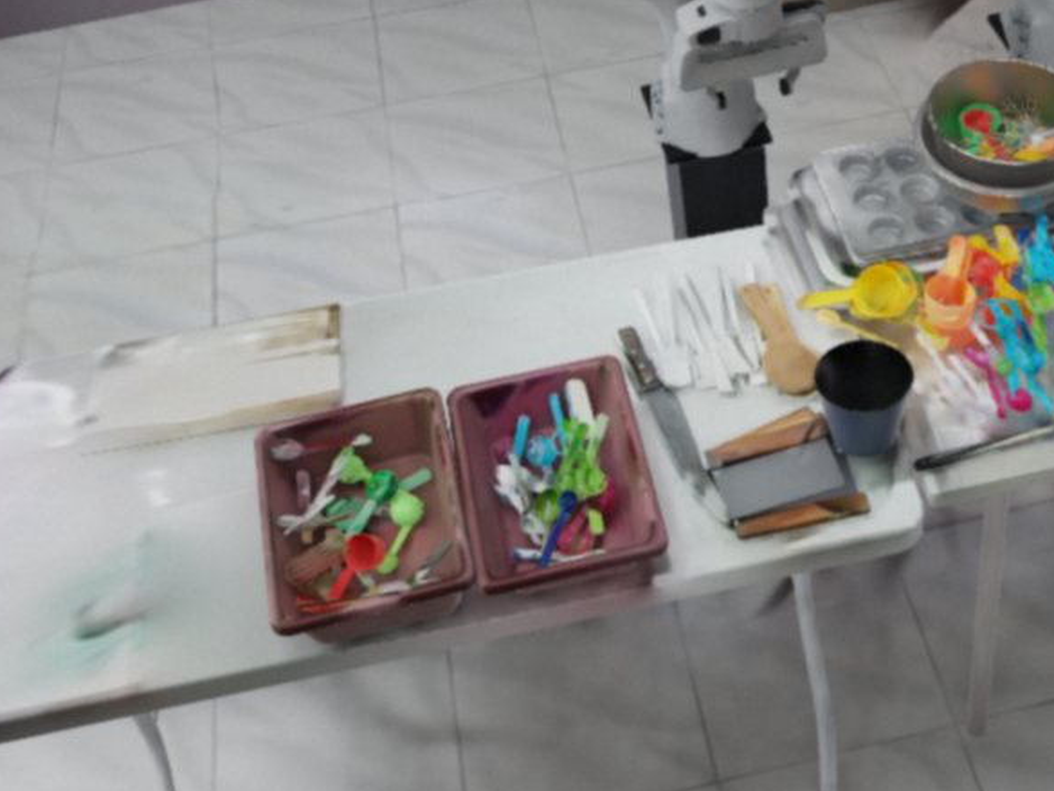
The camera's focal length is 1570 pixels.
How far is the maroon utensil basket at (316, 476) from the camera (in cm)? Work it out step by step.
True span ≈ 23.9 cm
Edge pixels: (263, 538), (463, 497)
Span in the image = sqrt((463 - 263)^2 + (538 - 497)^2) = 204 px
Depth = focal length * true span / span in the image = 1570 * 23.9 / 204 = 183.9 cm
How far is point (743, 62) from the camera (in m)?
2.011
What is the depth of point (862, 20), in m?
3.989
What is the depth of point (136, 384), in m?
2.181
